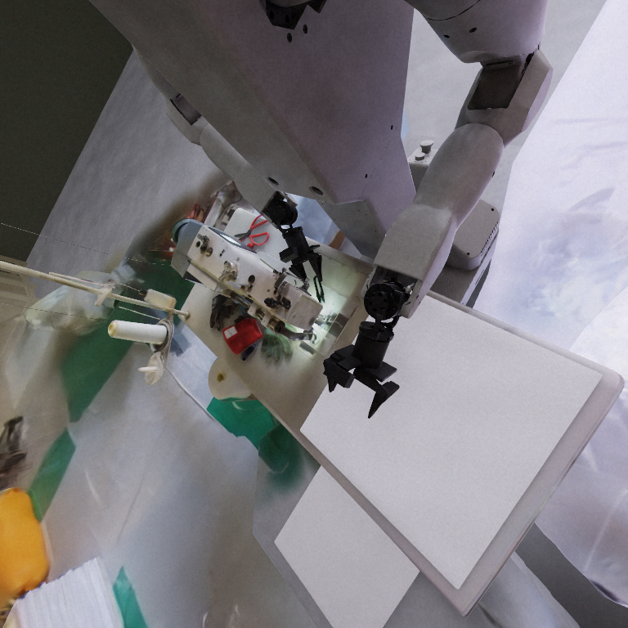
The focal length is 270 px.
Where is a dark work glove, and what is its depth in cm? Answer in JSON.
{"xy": [220, 305], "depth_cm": 98.6}
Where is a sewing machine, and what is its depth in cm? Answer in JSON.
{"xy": [248, 278], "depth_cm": 64.7}
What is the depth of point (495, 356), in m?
0.550
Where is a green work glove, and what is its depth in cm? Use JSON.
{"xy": [274, 339], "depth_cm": 82.3}
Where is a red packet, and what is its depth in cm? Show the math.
Pixel: (244, 338)
Endpoints: (226, 343), (260, 328)
Apparent size = sqrt((260 - 226)^2 + (343 - 328)^2) = 37 px
Real size ≈ 12.9 cm
Distance = focal length * real size / apparent size = 270 * 12.9 / 37 = 94.1 cm
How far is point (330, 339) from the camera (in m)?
0.750
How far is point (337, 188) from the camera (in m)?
0.469
